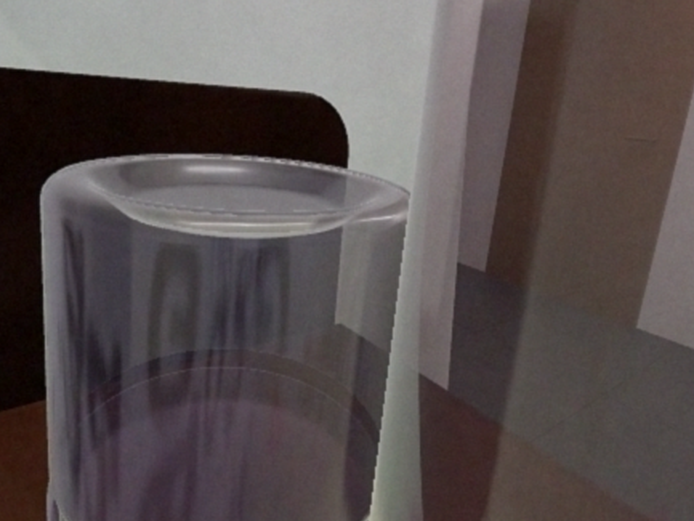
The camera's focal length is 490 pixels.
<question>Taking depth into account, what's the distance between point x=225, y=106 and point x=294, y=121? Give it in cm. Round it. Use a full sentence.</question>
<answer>Between point x=225, y=106 and point x=294, y=121, the distance is 3 centimetres.</answer>
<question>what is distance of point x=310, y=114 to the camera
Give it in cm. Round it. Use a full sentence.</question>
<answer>Judging by eye, point x=310, y=114 is 19 centimetres from the camera.</answer>
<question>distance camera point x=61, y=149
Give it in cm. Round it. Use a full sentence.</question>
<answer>The estimated depth of point x=61, y=149 from the camera is 13 centimetres.</answer>
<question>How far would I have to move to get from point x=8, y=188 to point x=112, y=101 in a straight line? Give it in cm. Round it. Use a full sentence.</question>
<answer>A string stretched from point x=8, y=188 to point x=112, y=101 would measure 4 centimetres.</answer>
